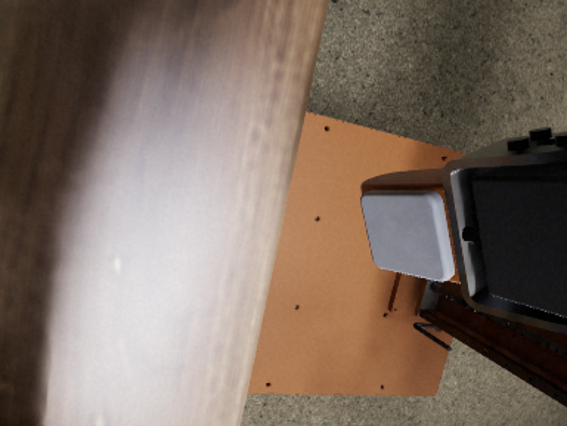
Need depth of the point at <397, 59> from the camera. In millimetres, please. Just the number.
1153
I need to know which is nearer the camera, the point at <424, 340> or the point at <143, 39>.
point at <143, 39>
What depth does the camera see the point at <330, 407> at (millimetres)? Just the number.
1297
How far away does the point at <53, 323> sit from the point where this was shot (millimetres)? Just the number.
143
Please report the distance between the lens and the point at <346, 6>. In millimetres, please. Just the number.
1067
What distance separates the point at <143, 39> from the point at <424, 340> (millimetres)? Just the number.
980
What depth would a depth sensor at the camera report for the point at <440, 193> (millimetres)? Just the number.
95
